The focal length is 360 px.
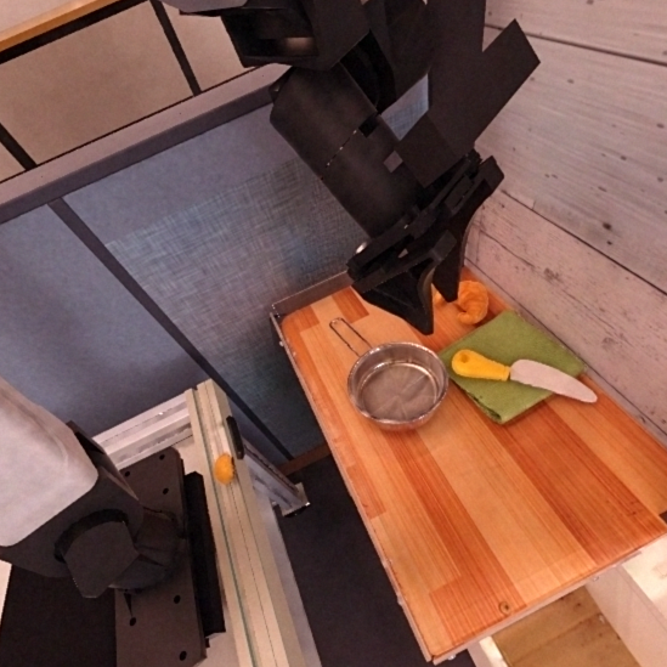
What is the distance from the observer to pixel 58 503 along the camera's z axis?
0.624 feet

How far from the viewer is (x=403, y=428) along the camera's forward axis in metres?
0.334

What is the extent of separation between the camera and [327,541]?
0.751 meters

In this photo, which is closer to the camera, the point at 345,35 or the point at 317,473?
the point at 345,35

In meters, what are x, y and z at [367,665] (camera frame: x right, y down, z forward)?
(0.067, 0.635, 0.588)

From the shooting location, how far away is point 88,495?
0.660 ft

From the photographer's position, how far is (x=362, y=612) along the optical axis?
64.5 centimetres

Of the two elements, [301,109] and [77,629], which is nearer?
[301,109]

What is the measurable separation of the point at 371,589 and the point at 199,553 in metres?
0.538

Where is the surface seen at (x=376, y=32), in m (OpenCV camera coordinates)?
(0.027, -0.176, 0.243)

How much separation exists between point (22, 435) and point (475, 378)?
13.81 inches

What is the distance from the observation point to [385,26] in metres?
0.245

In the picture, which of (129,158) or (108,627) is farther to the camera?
(129,158)

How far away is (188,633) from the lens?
0.815ft

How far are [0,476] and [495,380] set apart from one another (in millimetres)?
373

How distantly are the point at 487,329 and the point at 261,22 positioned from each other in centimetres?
31.7

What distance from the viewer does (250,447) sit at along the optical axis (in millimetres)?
578
